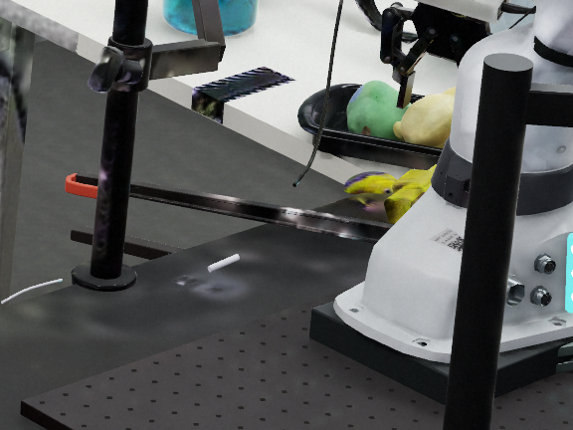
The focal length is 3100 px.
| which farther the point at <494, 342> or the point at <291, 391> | The point at <291, 391> |
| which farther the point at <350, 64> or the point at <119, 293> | The point at <350, 64> |
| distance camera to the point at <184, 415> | 2.52m |
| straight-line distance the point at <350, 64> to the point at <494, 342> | 1.24m |
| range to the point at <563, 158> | 2.62m |
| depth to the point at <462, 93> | 2.62m |
